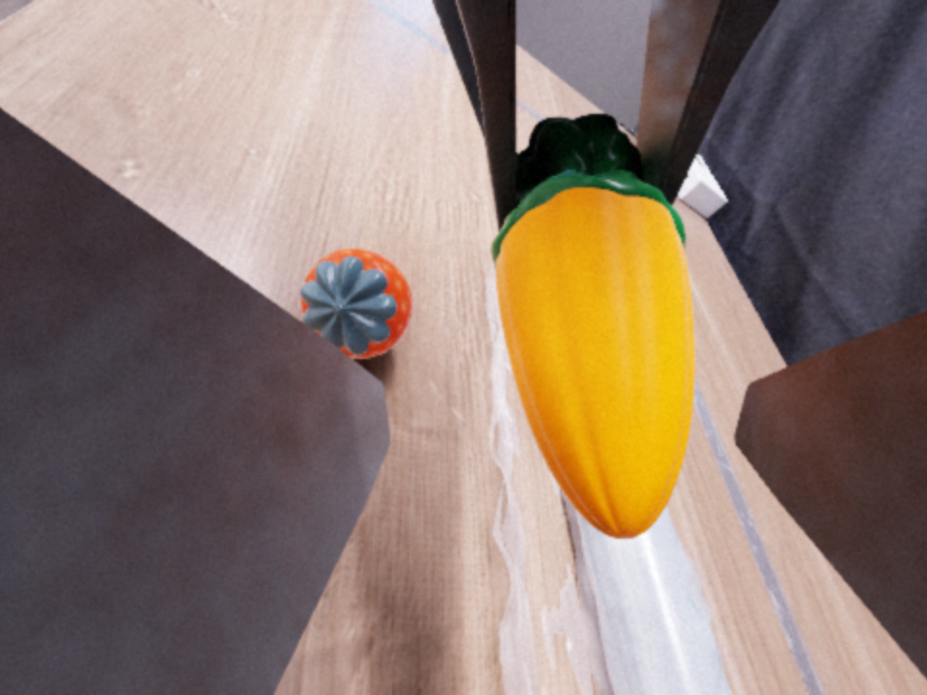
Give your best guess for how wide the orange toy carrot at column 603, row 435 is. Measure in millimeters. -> Approx. 32 millimeters
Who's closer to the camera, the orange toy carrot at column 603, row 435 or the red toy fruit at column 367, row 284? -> The orange toy carrot
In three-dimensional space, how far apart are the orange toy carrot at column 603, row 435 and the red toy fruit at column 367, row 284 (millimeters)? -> Approx. 136 millimeters
